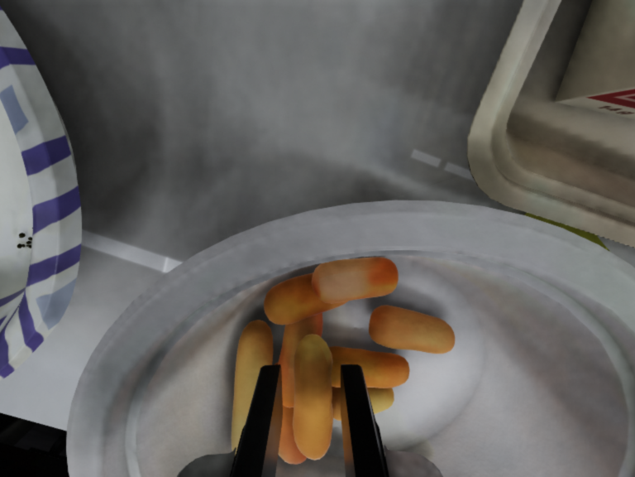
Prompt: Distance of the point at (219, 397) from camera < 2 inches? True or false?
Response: False.

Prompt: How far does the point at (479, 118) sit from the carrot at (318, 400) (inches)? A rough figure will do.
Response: Just about 4 inches.

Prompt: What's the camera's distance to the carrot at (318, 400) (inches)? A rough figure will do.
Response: About 4 inches from the camera.

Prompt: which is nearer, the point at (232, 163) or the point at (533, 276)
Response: The closer one is the point at (533, 276).

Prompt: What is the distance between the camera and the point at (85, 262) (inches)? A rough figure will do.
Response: Roughly 5 inches from the viewpoint.

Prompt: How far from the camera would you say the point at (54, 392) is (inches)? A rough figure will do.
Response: The depth is 5 inches.

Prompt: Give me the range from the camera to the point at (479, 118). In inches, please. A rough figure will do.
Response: Somewhere near 3 inches.

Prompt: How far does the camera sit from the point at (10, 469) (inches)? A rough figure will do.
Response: 17 inches, roughly.

